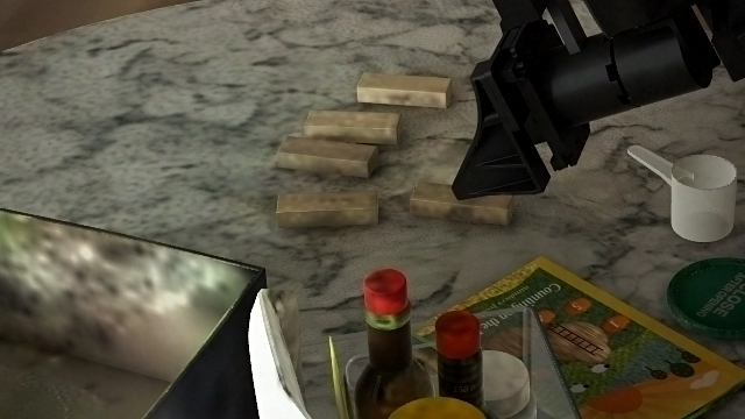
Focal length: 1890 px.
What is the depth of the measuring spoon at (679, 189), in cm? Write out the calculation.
Physical size ≈ 5.5 cm
Opposite edges: (674, 231), (684, 157)
Apparent size = sqrt((684 - 674)^2 + (231 - 157)^2) = 75 px
Distance from the camera = focal length * physical size / apparent size = 1890 * 5.5 / 75 = 138.6 cm
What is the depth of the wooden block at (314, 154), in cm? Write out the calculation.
Physical size ≈ 7.8 cm
Opposite edges: (278, 150), (376, 162)
Apparent size = sqrt((376 - 278)^2 + (162 - 150)^2) = 99 px
Distance from the camera = focal length * physical size / apparent size = 1890 * 7.8 / 99 = 148.9 cm
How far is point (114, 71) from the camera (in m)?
1.64
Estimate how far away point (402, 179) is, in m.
1.47
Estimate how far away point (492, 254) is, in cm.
137.9
